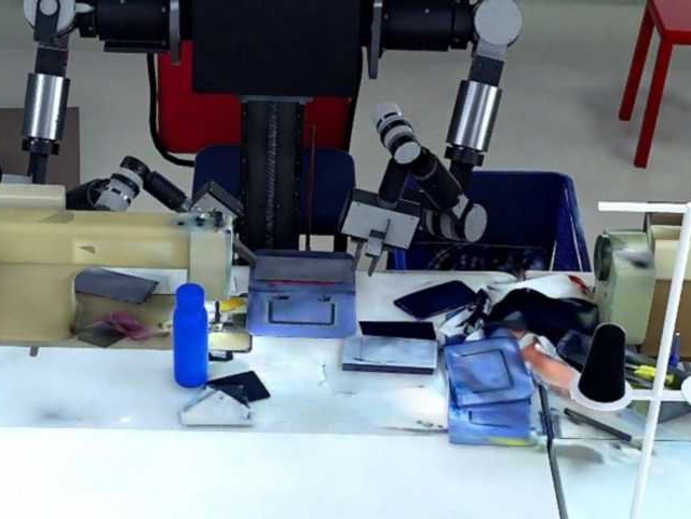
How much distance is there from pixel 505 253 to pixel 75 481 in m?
1.500

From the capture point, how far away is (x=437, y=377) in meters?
3.158

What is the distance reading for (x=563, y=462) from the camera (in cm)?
297.5

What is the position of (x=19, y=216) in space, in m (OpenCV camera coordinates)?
(-0.582, -0.076, 3.121)

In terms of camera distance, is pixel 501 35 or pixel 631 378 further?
pixel 501 35

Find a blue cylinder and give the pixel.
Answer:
[192,336]

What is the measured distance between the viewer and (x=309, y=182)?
13.110ft

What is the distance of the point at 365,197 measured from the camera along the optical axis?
324.3 cm

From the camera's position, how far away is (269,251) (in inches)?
136.90

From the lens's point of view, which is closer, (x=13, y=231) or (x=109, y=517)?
(x=109, y=517)

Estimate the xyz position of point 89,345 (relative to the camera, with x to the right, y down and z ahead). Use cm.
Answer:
(-46.8, 15.7, 318.9)

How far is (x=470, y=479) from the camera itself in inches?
115.16

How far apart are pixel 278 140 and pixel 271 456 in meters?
1.111

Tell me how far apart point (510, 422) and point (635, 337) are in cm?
32.0

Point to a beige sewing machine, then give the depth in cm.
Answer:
(45, 256), 313.1 cm

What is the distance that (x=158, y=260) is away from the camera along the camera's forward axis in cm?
314.3

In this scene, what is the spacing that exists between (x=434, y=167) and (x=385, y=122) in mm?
147

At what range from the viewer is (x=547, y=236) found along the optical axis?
415.9 centimetres

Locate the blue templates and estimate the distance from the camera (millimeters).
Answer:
(466, 368), 3167 millimeters

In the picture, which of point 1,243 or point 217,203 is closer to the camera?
point 1,243
